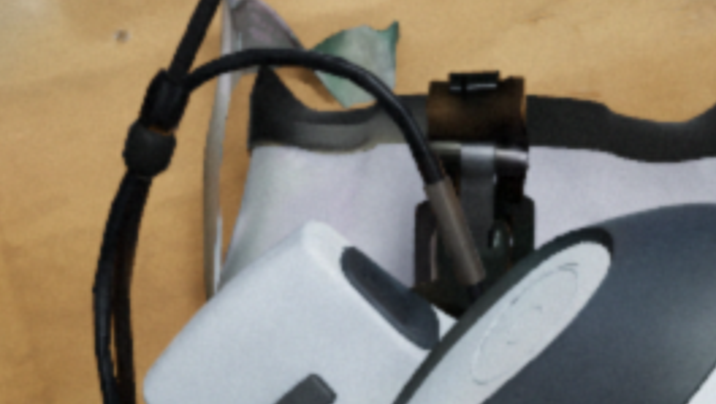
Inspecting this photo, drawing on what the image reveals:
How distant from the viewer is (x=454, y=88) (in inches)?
27.78

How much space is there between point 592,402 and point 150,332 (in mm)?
397

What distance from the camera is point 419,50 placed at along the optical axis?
89.9 centimetres

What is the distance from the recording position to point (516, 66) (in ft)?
2.93

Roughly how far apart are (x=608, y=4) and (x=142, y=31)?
176 mm

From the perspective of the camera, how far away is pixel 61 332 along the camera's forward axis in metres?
0.84

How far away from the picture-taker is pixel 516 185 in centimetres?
66.9

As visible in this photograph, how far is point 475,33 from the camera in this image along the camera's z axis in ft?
2.96

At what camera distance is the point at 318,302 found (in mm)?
578

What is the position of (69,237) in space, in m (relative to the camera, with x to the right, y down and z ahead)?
(-0.104, 0.013, 0.864)

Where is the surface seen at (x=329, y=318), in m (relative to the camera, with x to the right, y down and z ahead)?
(-0.007, 0.028, 0.578)

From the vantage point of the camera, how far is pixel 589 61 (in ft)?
2.93

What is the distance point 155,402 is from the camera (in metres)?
0.60

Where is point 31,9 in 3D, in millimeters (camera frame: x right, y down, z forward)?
(-124, -73, 919)
